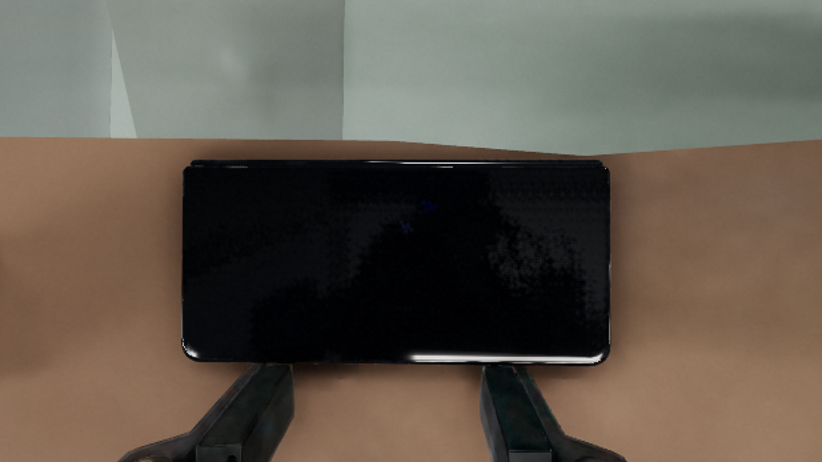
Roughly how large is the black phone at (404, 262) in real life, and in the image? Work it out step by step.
Real size ≈ 15.5 cm
Edges: (181, 262), (609, 262)
Size in pixels = 609 - 181 = 428 px
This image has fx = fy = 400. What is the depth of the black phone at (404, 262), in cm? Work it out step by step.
Distance = focal length · real size / size in pixels = 400 · 15.5 / 428 = 14.5 cm
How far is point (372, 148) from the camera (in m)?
0.158
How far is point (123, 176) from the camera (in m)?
0.160
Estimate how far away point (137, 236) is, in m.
0.159
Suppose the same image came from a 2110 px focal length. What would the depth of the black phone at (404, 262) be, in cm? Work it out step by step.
Distance = focal length · real size / size in pixels = 2110 · 15.5 / 428 = 76.4 cm
